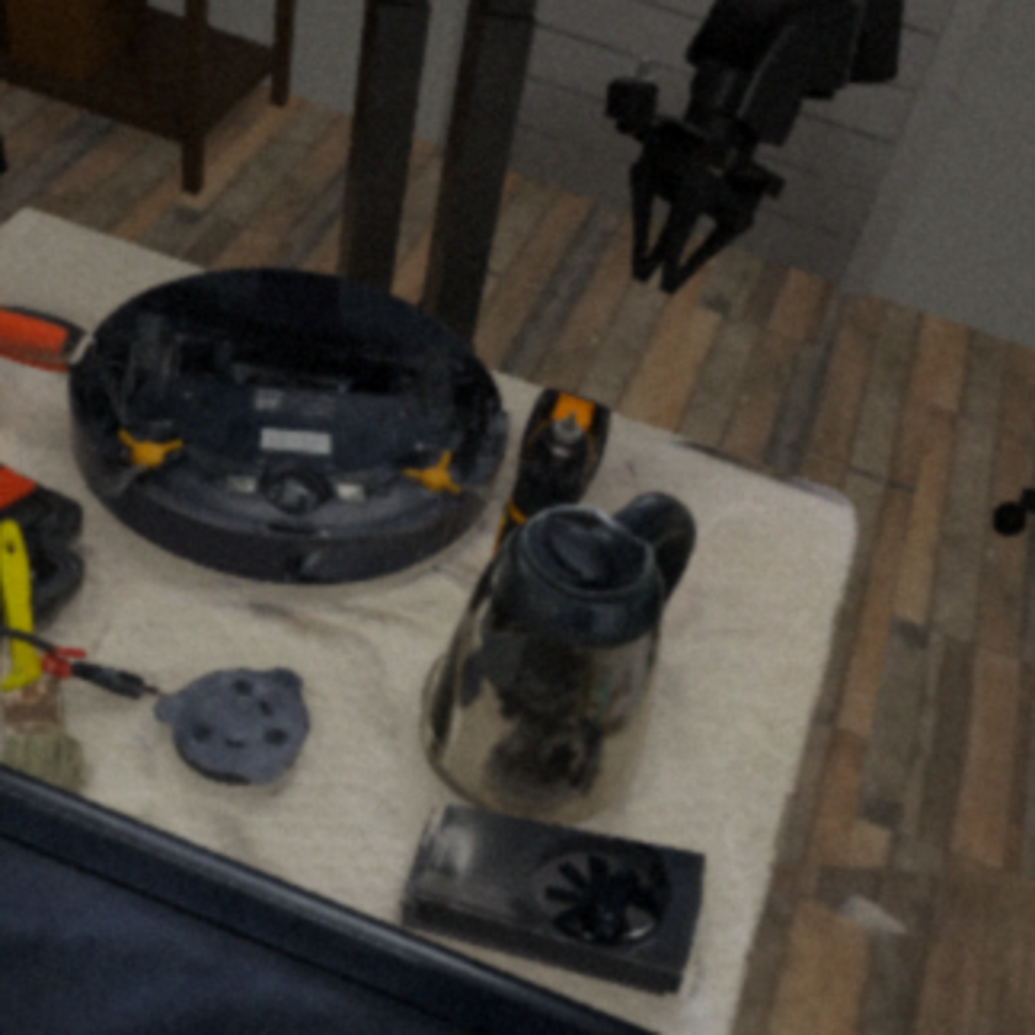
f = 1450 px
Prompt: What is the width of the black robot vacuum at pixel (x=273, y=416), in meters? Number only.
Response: 0.333

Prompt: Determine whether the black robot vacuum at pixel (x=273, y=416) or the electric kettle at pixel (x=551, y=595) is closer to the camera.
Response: electric kettle

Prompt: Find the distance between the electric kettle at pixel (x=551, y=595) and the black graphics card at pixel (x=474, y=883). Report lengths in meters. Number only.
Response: 0.182

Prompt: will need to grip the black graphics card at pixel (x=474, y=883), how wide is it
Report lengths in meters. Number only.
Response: 0.089

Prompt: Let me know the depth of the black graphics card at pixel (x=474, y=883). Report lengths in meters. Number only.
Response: 0.892

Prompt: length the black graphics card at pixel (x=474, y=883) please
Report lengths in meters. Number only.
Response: 0.180

